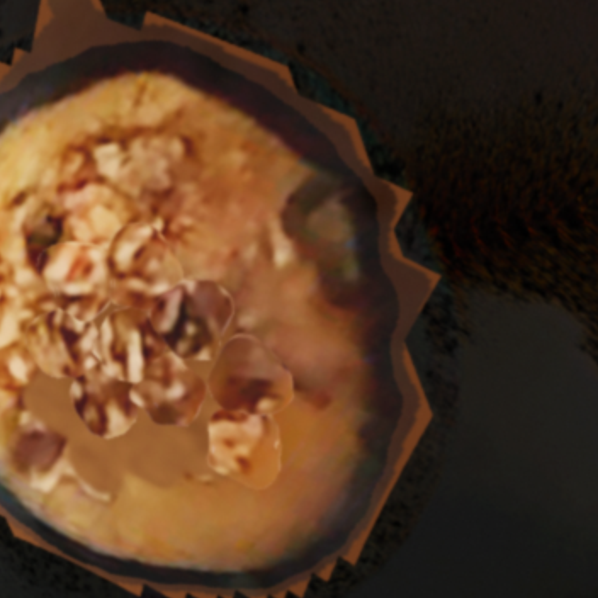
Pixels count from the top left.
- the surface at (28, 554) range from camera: 21.4 centimetres
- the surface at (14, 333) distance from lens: 20.3 centimetres
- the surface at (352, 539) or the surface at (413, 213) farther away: The surface at (352, 539)
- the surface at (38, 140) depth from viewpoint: 18.3 centimetres
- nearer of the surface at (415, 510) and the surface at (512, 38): The surface at (512, 38)
